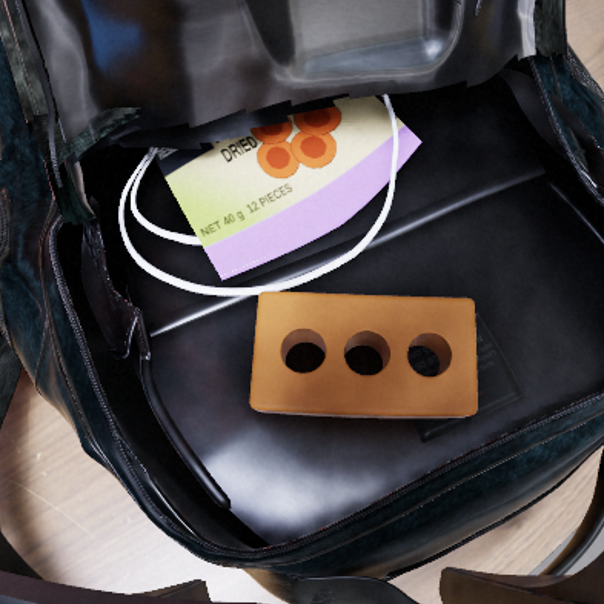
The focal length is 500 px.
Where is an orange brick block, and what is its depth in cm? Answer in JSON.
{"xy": [383, 332], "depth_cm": 21.7}
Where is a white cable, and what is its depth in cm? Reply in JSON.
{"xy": [165, 234], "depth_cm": 26.1}
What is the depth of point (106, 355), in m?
0.257
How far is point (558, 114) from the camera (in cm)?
26.6
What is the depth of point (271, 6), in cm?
19.0
